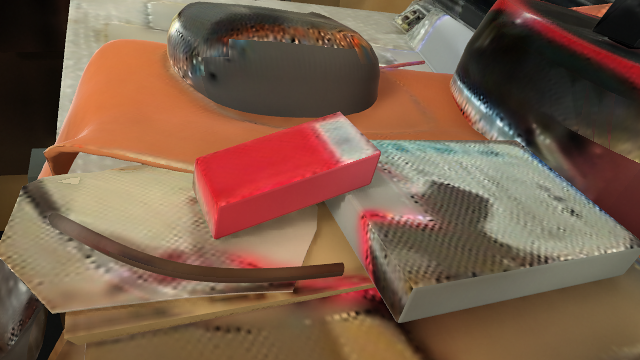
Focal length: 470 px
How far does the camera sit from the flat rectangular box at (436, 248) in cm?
11.0
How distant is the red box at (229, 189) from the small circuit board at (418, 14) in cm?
60.1
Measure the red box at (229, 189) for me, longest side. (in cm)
4.7
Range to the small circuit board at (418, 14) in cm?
64.7
